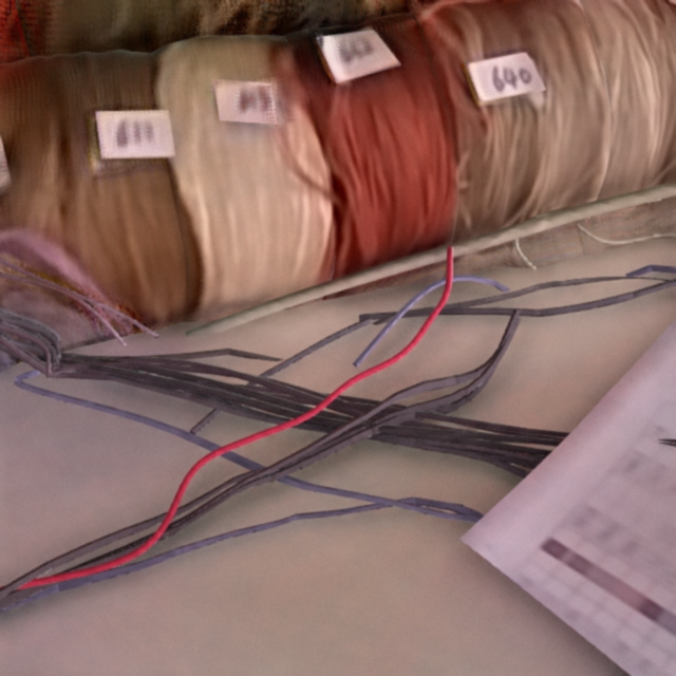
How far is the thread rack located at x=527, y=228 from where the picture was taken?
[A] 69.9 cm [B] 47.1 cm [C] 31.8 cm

B

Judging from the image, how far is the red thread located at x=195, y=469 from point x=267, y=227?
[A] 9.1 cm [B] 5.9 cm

A

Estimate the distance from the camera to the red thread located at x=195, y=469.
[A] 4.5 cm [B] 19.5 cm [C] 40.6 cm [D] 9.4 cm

C

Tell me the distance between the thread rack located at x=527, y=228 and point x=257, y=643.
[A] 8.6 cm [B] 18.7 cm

B

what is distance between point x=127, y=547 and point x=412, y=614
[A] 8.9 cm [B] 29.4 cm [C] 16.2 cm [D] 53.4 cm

A

